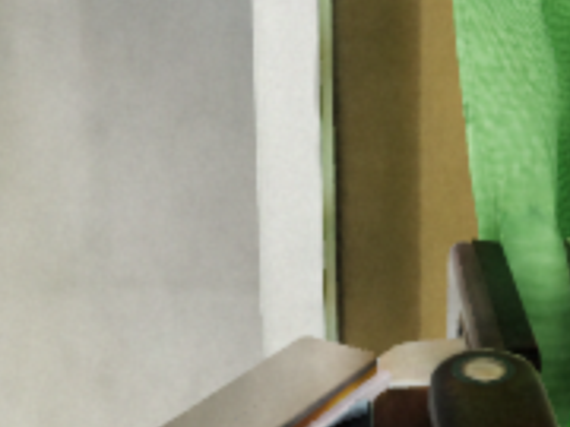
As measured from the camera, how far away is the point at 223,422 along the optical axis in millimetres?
109

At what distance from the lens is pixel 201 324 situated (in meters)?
0.798

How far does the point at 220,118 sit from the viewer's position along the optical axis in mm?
775

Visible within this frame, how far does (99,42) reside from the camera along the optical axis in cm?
77.3

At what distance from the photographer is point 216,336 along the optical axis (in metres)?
0.799

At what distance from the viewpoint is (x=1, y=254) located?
0.801m

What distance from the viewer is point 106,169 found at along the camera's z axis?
786 mm

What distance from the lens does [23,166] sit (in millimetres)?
790

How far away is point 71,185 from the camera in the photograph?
0.789 meters
